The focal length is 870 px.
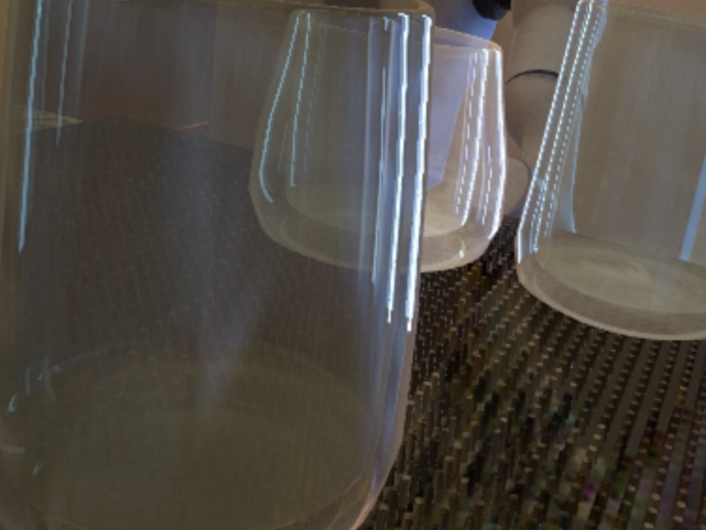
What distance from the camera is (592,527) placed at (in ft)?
0.640

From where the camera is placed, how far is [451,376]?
0.877 feet

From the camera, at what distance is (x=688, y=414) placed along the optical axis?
0.860 feet

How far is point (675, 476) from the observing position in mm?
230

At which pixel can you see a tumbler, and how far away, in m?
(220, 102), 0.129 m

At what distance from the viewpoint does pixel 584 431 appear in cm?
24.5

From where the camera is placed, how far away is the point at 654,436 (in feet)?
0.814

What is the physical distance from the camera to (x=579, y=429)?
238 millimetres
